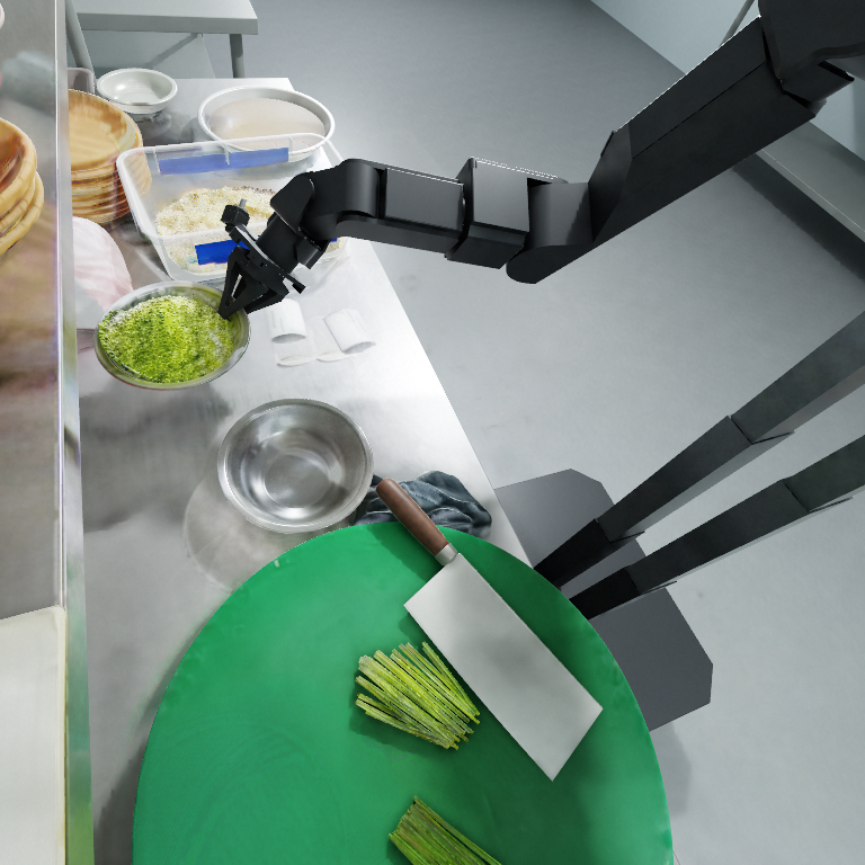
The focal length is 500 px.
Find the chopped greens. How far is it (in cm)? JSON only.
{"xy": [176, 354], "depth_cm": 58.9}
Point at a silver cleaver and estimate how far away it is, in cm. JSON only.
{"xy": [537, 692], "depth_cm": 48.5}
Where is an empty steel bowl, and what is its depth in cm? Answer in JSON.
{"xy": [268, 485], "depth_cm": 64.4}
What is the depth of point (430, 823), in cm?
41.6
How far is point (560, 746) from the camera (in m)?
0.465
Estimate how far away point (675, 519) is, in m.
1.627
